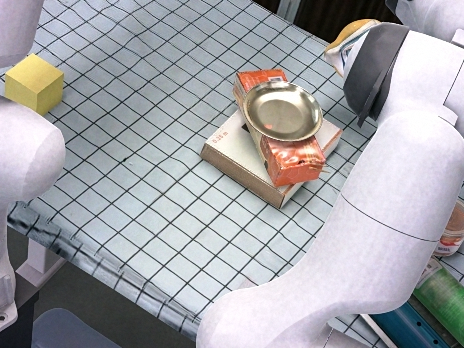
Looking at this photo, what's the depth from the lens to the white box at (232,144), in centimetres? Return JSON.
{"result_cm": 164}
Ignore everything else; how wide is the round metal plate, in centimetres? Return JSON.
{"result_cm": 14}
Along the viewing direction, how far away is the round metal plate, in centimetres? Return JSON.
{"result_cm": 165}
